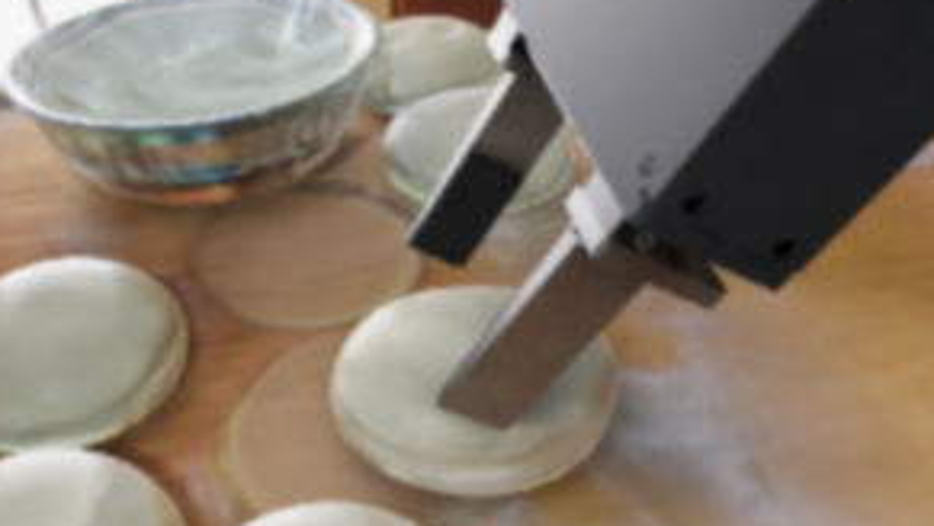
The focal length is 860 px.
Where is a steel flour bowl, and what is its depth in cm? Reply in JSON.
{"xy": [216, 59], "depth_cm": 52.0}
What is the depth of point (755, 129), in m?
0.17
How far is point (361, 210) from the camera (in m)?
0.44
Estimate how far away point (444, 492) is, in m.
0.29
